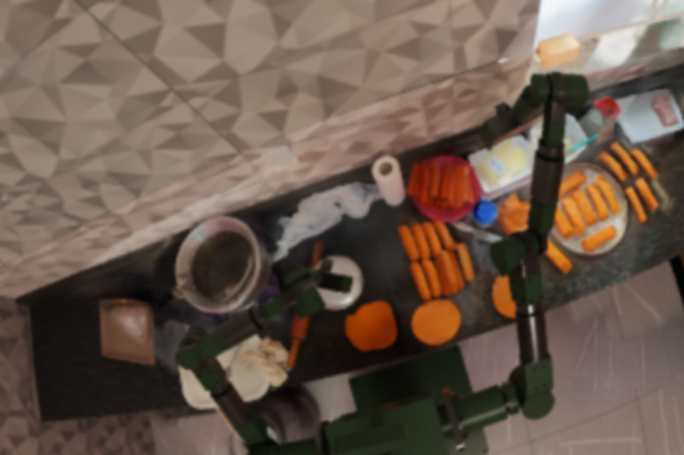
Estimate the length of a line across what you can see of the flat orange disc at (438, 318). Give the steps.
Actual size ≈ 14.1 cm
Edges: (419, 339), (452, 305)
Size in pixels = √((452 − 419)² + (339 − 305)²) = 47 px
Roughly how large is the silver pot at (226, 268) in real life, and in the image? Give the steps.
Actual size ≈ 30.9 cm
Edges: (216, 312), (227, 216)
Size in pixels = √((227 − 216)² + (312 − 216)²) = 97 px
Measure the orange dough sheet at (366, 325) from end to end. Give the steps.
Actual size ≈ 15.7 cm
Edges: (344, 329), (395, 322)
Size in pixels = √((395 − 344)² + (329 − 322)²) = 51 px
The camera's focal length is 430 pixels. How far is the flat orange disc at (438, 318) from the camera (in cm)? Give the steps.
Depth = focal length × actual size ÷ size in pixels = 430 × 14.1 ÷ 47 = 129.0 cm
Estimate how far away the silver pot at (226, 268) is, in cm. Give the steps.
Depth = focal length × actual size ÷ size in pixels = 430 × 30.9 ÷ 97 = 137.0 cm
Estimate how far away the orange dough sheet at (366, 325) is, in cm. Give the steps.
Depth = focal length × actual size ÷ size in pixels = 430 × 15.7 ÷ 51 = 132.4 cm
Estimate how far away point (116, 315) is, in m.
1.535
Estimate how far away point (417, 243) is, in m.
1.272
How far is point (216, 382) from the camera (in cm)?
101.6
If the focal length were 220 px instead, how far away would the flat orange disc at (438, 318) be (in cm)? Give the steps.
Depth = focal length × actual size ÷ size in pixels = 220 × 14.1 ÷ 47 = 66.0 cm
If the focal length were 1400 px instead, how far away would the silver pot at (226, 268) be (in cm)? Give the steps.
Depth = focal length × actual size ÷ size in pixels = 1400 × 30.9 ÷ 97 = 446.0 cm
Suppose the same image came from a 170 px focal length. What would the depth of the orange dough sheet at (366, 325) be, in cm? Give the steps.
Depth = focal length × actual size ÷ size in pixels = 170 × 15.7 ÷ 51 = 52.3 cm
